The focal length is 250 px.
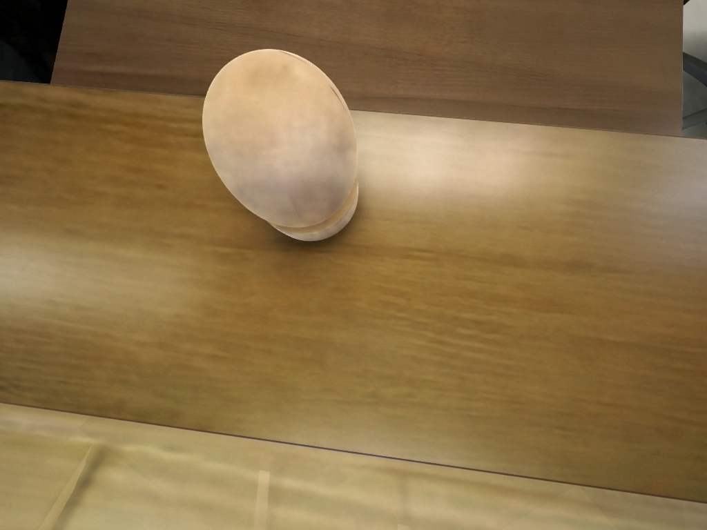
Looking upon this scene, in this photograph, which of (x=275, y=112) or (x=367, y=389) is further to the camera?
(x=367, y=389)

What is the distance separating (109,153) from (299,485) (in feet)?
0.549

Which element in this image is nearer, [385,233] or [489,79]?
[385,233]

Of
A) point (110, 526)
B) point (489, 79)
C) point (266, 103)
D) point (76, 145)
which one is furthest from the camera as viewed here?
point (489, 79)

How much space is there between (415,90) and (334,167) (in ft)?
0.811

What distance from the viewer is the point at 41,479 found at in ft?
0.323

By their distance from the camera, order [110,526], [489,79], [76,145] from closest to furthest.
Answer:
[110,526], [76,145], [489,79]

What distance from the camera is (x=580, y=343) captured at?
0.339 ft

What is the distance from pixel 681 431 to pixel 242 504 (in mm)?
174

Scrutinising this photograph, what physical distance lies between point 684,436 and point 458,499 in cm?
9.2

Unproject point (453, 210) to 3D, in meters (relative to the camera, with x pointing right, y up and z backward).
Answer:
(0.043, 0.024, -0.109)

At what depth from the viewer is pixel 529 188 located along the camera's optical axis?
0.108 m

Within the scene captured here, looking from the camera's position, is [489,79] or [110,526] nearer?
[110,526]

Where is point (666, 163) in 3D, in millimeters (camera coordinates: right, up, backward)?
(132, 43, -107)

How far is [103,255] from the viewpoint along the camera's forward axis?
0.113m

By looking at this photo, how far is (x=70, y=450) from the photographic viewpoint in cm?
10.7

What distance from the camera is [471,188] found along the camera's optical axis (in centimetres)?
10.9

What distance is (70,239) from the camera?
114 millimetres

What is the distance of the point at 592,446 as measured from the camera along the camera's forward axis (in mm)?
101

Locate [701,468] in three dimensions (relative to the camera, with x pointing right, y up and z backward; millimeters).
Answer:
(136, -79, -99)

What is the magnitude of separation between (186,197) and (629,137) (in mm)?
194

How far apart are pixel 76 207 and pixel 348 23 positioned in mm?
289

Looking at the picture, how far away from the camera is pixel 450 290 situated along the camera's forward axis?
107 mm
